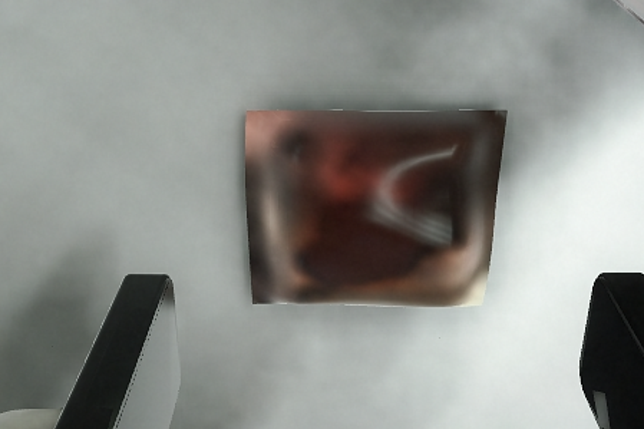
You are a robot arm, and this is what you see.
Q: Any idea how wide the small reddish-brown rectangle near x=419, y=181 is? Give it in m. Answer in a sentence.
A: The real width of the small reddish-brown rectangle near x=419, y=181 is roughly 0.056m.
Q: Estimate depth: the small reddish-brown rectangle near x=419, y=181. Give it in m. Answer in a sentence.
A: The distance between the lens and the small reddish-brown rectangle near x=419, y=181 is 0.160m.
